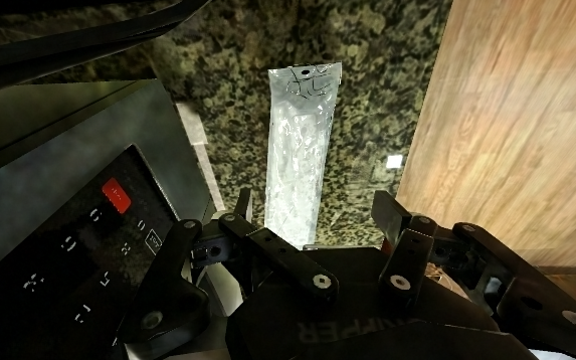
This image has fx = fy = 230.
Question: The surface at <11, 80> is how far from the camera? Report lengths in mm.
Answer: Somewhere near 66 millimetres.

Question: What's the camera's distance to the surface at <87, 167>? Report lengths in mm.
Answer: 90 millimetres.

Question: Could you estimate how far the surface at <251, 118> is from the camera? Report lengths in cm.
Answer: 18.8 centimetres.

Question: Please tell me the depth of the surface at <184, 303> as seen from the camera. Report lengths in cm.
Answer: That's 7.0 centimetres.

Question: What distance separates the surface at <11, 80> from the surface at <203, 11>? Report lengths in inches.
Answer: Straight line: 4.5 inches.

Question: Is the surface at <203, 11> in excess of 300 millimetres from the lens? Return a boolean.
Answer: false

